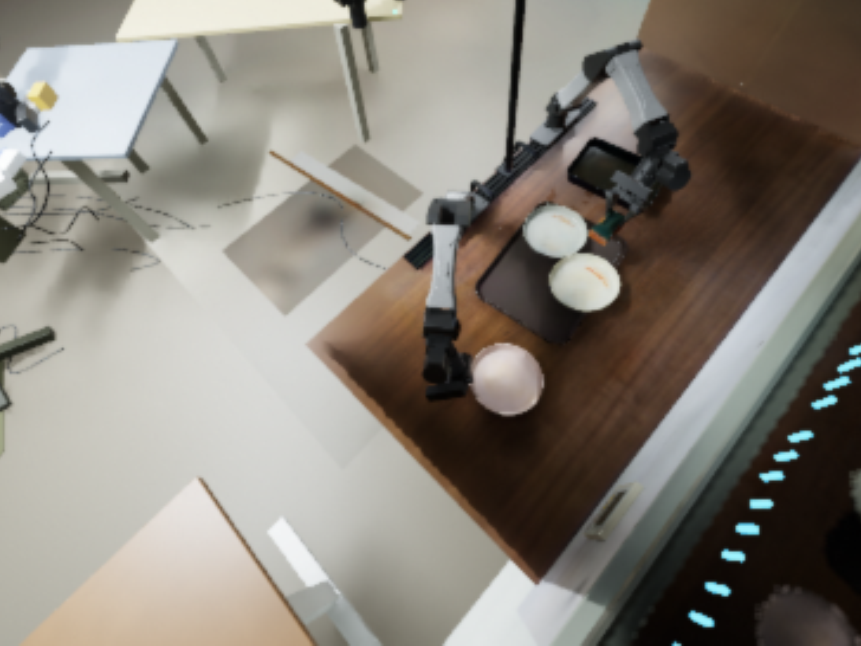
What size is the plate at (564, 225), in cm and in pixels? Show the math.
Actual size ≈ 18.9 cm
Edges: (522, 231), (586, 231)
Size in pixels = 586 - 522 = 64 px
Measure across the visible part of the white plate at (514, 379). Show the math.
Actual size ≈ 18.1 cm
Edges: (507, 343), (507, 413)
Size in pixels = 413 - 343 = 70 px
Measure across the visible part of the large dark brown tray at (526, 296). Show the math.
Actual size ≈ 30.2 cm
Edges: (497, 256), (581, 322)
Size in pixels = sqrt((581 - 497)^2 + (322 - 256)^2) = 107 px
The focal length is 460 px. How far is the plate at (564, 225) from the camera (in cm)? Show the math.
Distance from the camera = focal length * actual size / size in pixels = 460 * 18.9 / 64 = 135.8 cm
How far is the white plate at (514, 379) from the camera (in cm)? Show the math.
Distance from the camera = focal length * actual size / size in pixels = 460 * 18.1 / 70 = 118.9 cm
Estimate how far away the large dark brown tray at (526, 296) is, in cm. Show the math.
Distance from the camera = focal length * actual size / size in pixels = 460 * 30.2 / 107 = 129.8 cm
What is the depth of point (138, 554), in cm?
111.1
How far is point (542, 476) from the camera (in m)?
1.099
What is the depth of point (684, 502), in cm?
71.7
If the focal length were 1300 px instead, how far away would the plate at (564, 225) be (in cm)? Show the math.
Distance from the camera = focal length * actual size / size in pixels = 1300 * 18.9 / 64 = 383.9 cm
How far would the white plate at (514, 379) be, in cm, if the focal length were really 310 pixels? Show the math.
Distance from the camera = focal length * actual size / size in pixels = 310 * 18.1 / 70 = 80.2 cm
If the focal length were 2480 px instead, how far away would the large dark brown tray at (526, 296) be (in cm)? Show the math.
Distance from the camera = focal length * actual size / size in pixels = 2480 * 30.2 / 107 = 700.0 cm
